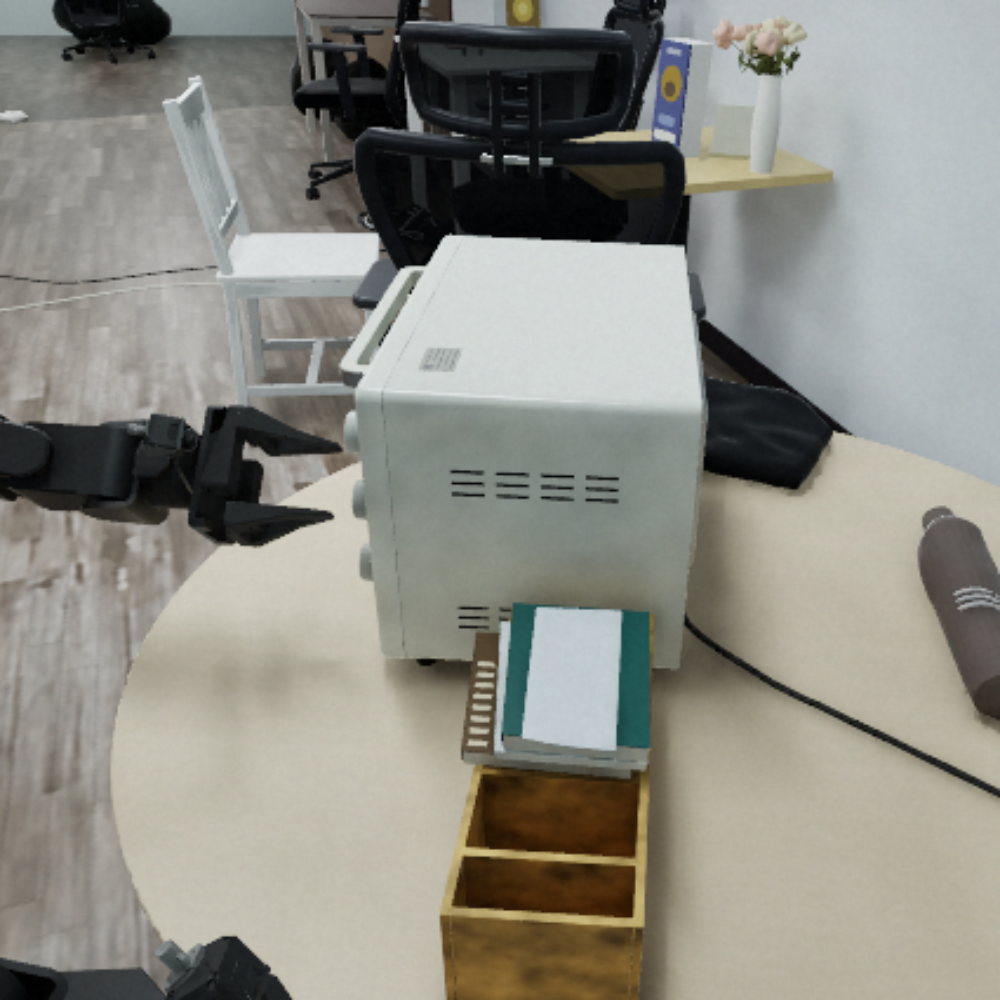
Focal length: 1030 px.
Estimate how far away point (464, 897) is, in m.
0.657
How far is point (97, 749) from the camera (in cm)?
184.6
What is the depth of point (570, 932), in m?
0.605
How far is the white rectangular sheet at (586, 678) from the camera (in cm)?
72.9
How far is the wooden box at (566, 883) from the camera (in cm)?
62.2
